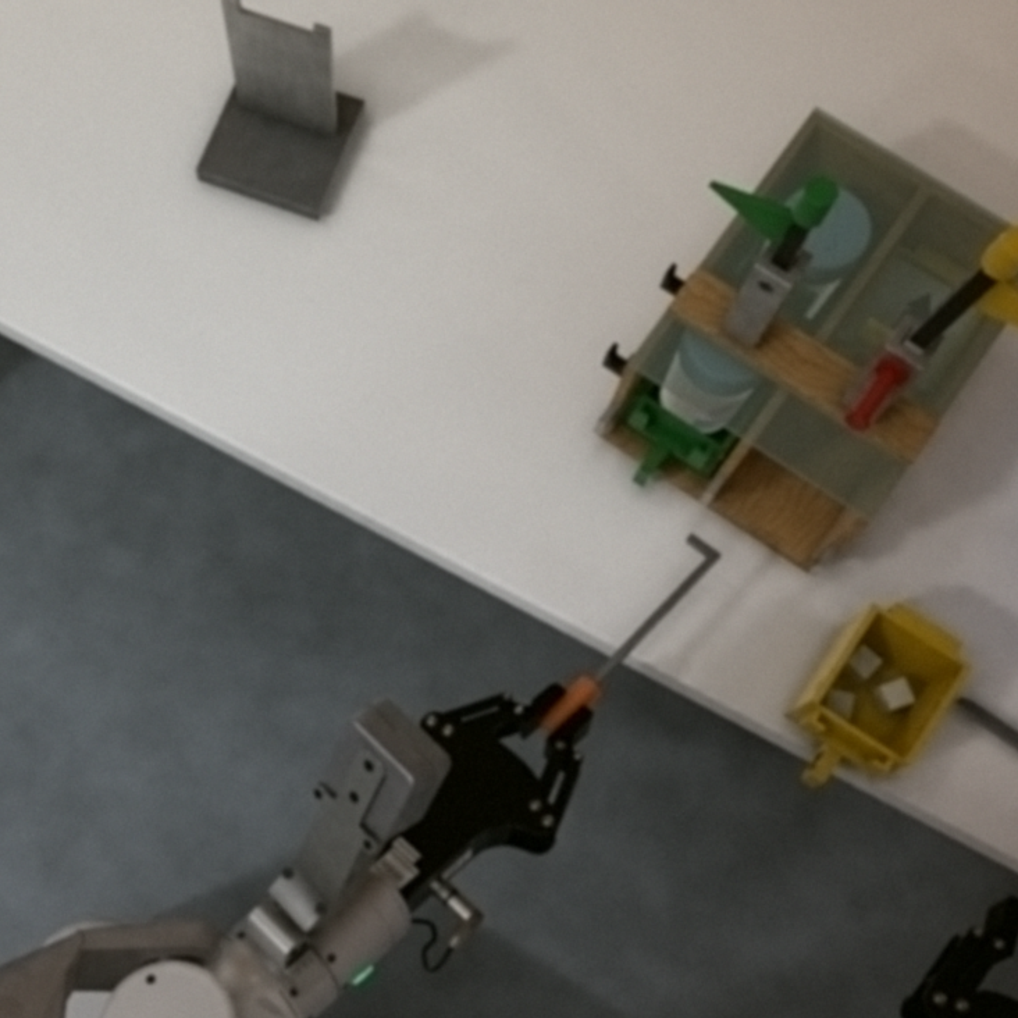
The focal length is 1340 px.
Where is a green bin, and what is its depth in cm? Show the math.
Position in the image: (644, 420)
Opposite edges: (621, 417), (709, 474)
Span in pixels = sqrt((709 - 621)**2 + (474 - 417)**2) = 105 px
Physical span ~ 5.9 cm
Depth = focal length * physical span / span in pixels = 1340 * 5.9 / 105 = 75.3 cm
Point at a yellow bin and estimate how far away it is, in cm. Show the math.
Position in the image: (901, 634)
Opposite edges: (817, 785), (925, 618)
Span in pixels = sqrt((925 - 817)**2 + (785 - 618)**2) = 199 px
Physical span ~ 10.4 cm
Depth = focal length * physical span / span in pixels = 1340 * 10.4 / 199 = 70.0 cm
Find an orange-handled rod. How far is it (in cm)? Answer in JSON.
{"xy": [586, 687], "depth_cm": 69.8}
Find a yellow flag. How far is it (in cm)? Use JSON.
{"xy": [982, 291], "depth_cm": 54.7}
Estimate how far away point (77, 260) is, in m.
0.816
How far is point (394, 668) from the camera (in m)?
1.382
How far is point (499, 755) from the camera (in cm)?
67.5
